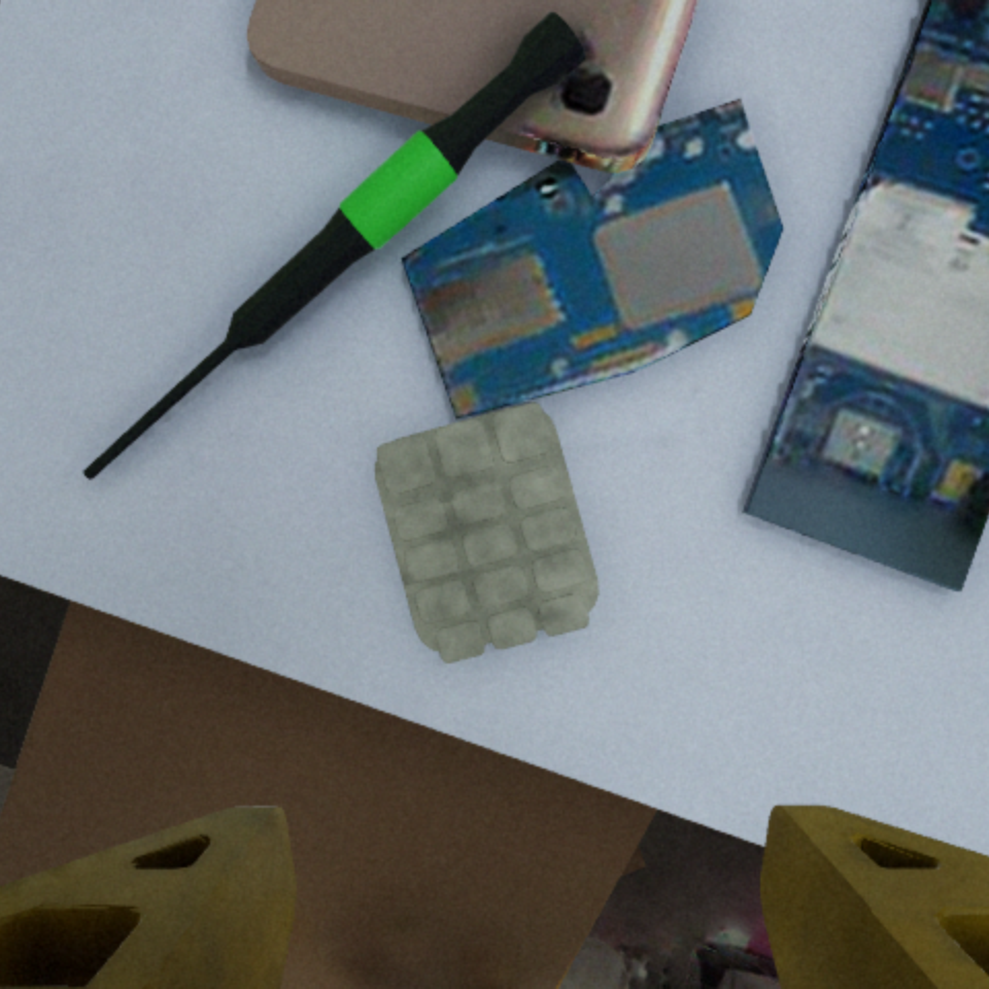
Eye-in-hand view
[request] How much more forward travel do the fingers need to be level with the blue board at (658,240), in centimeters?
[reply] 12.3
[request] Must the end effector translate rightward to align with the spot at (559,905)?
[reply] yes
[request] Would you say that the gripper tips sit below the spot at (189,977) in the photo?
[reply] no
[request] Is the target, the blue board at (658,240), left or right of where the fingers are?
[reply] right
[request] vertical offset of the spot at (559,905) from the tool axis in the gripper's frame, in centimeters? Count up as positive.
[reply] -13.0
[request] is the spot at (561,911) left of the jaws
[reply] no
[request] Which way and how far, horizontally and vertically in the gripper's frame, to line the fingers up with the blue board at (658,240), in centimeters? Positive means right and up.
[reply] (3.0, 4.3)
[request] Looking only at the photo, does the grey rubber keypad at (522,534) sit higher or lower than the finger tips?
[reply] higher
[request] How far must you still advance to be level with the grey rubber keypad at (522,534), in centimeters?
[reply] 9.6
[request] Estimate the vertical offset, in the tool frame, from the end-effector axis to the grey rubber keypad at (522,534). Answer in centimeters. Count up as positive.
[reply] -1.3
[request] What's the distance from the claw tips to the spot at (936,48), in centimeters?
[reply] 18.0
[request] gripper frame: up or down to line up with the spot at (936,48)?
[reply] up
